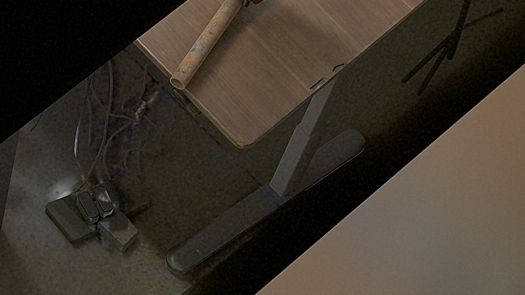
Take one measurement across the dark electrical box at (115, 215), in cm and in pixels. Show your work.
Real span ≈ 24.0 cm
Edges: (64, 235), (149, 203)
Span in pixels = sqrt((149 - 64)^2 + (235 - 203)^2) = 91 px
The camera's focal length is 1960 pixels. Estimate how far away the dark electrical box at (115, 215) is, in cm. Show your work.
Depth = focal length * real span / span in pixels = 1960 * 24.0 / 91 = 516.9 cm
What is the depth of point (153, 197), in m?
5.173
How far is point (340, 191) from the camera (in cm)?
529.9
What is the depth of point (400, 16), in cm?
456.3
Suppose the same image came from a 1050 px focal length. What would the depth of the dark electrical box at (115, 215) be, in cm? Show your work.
Depth = focal length * real span / span in pixels = 1050 * 24.0 / 91 = 276.9 cm
